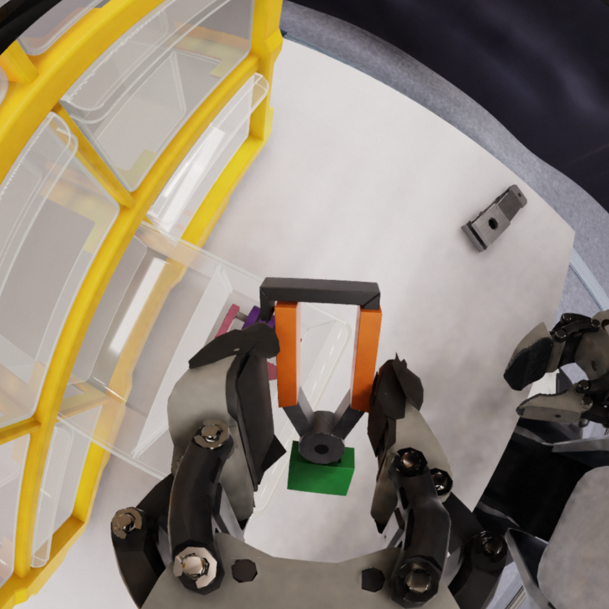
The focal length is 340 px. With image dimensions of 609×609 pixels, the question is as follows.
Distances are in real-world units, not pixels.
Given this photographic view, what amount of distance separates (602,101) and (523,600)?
210.9cm

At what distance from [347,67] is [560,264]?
33.5 centimetres

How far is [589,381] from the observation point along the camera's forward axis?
0.543 ft

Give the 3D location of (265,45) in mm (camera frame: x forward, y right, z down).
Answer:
(159, -25, -154)

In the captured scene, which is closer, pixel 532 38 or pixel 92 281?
pixel 92 281

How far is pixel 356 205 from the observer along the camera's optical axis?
0.29 m

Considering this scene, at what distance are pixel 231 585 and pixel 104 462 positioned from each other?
242mm

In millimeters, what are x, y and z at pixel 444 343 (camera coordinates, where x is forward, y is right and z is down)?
(288, 127, 34)

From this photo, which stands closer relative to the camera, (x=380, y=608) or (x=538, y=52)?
(x=380, y=608)

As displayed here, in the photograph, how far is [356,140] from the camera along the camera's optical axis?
0.30 metres

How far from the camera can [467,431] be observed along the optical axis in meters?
0.28

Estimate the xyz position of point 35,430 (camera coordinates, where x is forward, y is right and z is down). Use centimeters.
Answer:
(12.3, -13.6, 5.7)

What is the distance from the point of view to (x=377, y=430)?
10.2 cm

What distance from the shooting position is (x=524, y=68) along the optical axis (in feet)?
2.77

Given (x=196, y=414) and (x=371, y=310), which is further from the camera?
(x=371, y=310)

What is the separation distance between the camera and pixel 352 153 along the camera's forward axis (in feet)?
0.98

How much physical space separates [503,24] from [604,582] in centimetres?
141.3

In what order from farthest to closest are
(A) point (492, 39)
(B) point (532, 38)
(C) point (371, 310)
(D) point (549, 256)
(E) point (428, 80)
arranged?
(E) point (428, 80) → (A) point (492, 39) → (B) point (532, 38) → (D) point (549, 256) → (C) point (371, 310)

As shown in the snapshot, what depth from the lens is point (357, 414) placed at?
122 mm

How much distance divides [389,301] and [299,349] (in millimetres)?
180

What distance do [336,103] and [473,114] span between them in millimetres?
1183

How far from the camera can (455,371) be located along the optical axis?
0.29 meters

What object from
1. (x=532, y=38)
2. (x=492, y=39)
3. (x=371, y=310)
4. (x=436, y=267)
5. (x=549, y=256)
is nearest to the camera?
(x=371, y=310)
